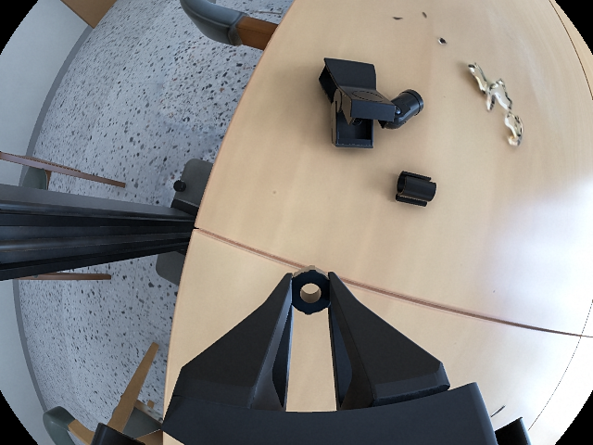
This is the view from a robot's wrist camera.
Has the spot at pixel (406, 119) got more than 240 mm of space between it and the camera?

No.

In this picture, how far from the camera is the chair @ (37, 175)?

534 mm.

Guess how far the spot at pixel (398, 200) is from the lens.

163 mm.

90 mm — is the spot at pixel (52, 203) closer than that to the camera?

No.

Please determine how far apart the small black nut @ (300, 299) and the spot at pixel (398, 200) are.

108 mm.

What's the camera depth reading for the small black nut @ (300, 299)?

103 mm.

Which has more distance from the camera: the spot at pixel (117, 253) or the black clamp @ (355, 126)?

The spot at pixel (117, 253).

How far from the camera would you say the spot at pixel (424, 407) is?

32 mm.

